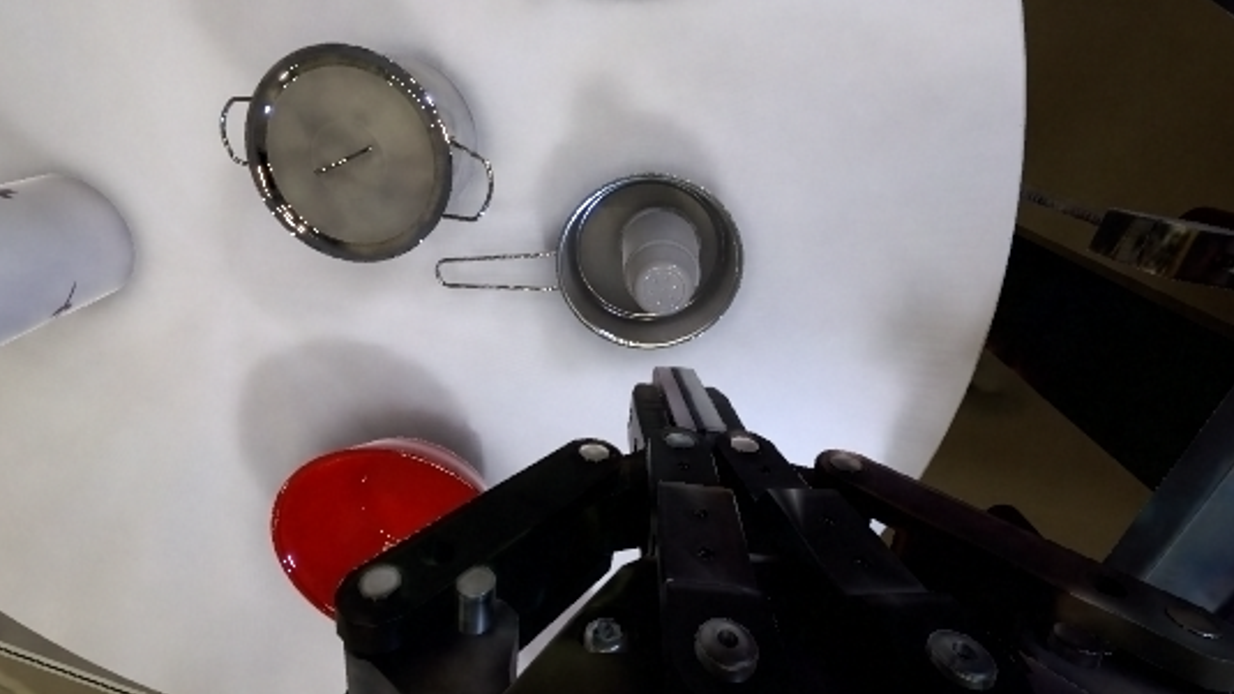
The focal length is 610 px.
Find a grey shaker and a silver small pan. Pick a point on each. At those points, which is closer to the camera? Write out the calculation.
Grey shaker: pixel (665, 259), depth ≈ 28.0 cm
Silver small pan: pixel (598, 261), depth ≈ 35.6 cm
Depths: 28.0 < 35.6
Closer to the camera: grey shaker
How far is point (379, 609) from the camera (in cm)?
7.9
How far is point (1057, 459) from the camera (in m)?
1.165
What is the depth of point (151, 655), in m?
0.561
